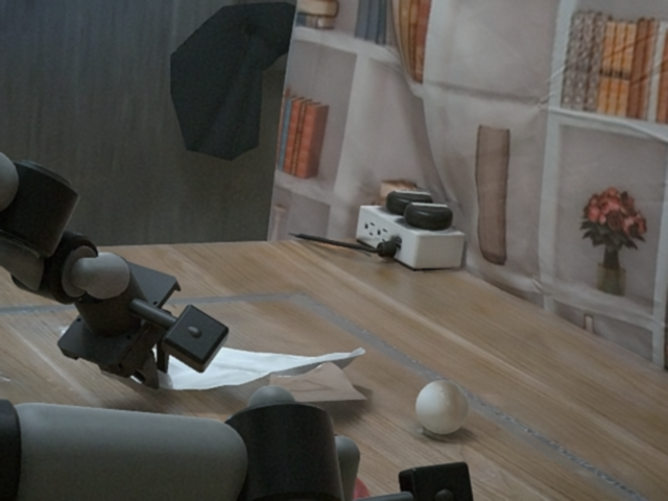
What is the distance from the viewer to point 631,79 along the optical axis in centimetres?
178.7

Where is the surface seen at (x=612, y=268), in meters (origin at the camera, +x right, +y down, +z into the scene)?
(0.303, 0.020, 1.832)

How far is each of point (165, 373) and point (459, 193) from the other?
0.66 metres

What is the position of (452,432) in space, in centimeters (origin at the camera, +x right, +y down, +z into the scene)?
(10.7, 16.5, 152.2)

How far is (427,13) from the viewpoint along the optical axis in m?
2.04

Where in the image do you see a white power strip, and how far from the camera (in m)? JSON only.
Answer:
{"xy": [431, 244], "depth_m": 2.042}

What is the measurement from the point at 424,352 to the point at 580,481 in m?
0.34

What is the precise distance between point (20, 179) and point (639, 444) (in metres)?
0.62

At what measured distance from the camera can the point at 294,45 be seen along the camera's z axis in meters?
2.27

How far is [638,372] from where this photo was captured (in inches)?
69.17

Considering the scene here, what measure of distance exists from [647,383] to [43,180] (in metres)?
0.72

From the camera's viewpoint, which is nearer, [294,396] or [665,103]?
[294,396]

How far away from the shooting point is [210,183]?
3.43 m

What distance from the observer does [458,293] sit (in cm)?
197.1

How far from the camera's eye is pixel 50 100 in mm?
3209

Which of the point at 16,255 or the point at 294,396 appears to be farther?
the point at 294,396

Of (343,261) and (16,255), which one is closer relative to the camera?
(16,255)

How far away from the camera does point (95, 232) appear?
3334mm

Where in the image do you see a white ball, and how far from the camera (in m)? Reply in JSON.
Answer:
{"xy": [437, 403], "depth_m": 1.491}

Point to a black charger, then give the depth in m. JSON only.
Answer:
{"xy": [435, 215], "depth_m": 2.040}
